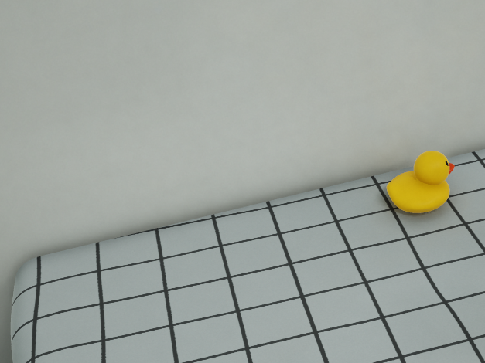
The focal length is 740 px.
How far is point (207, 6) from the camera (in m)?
0.517
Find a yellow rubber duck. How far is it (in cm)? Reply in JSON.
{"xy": [436, 167], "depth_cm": 58.0}
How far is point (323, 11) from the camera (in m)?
0.545
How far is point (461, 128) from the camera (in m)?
0.647
